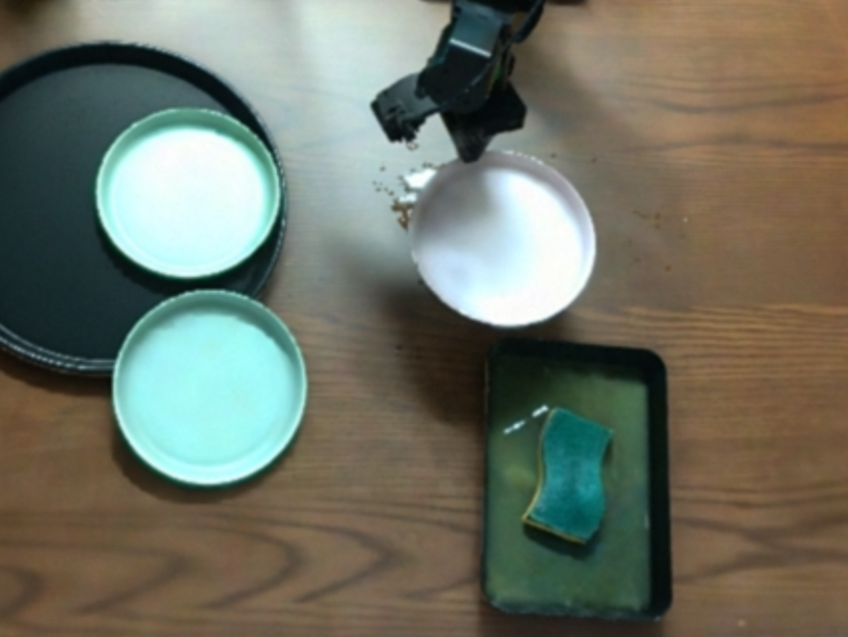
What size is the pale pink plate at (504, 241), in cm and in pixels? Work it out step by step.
Real span ≈ 18.5 cm
Endpoints: (408, 237), (595, 237)
Span in the image = 595 − 408 = 187 px
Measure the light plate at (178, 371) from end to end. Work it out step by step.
Real span ≈ 18.5 cm
Endpoints: (141, 454), (277, 318)
Span in the image = √((277 − 141)² + (454 − 318)²) = 192 px
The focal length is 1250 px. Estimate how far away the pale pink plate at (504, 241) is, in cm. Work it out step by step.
Distance = focal length × real span / span in the image = 1250 × 18.5 / 187 = 123.7 cm
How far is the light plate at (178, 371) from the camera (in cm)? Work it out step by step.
Distance = focal length × real span / span in the image = 1250 × 18.5 / 192 = 120.4 cm
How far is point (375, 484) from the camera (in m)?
1.234
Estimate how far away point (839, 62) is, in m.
1.472
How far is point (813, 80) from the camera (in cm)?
145.9
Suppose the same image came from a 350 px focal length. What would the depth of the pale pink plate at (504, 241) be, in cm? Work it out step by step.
Distance = focal length × real span / span in the image = 350 × 18.5 / 187 = 34.6 cm
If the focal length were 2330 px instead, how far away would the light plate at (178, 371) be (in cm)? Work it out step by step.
Distance = focal length × real span / span in the image = 2330 × 18.5 / 192 = 224.5 cm
